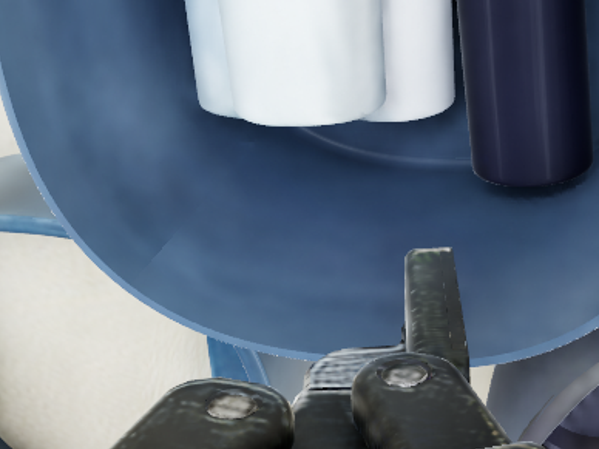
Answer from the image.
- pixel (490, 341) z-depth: 23.2 cm.
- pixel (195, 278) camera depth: 25.8 cm.
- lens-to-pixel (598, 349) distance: 25.7 cm.
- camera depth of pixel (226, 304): 25.4 cm.
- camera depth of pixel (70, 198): 24.8 cm.
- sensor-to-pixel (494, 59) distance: 26.8 cm.
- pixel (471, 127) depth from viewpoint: 28.3 cm.
